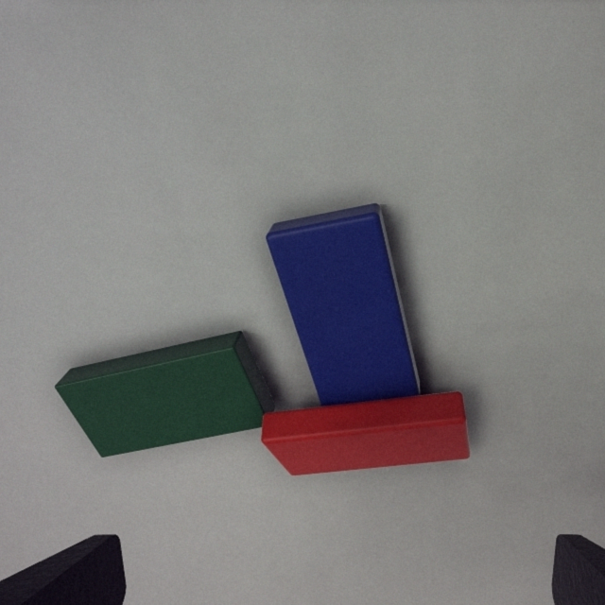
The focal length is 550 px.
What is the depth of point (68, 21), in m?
0.092
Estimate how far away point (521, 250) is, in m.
0.107
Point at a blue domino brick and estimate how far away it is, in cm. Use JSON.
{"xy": [317, 270], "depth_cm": 10.3}
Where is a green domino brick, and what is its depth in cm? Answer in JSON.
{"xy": [103, 393], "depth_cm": 11.9}
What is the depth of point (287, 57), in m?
0.093
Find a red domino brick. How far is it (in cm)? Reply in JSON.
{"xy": [424, 424], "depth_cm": 10.9}
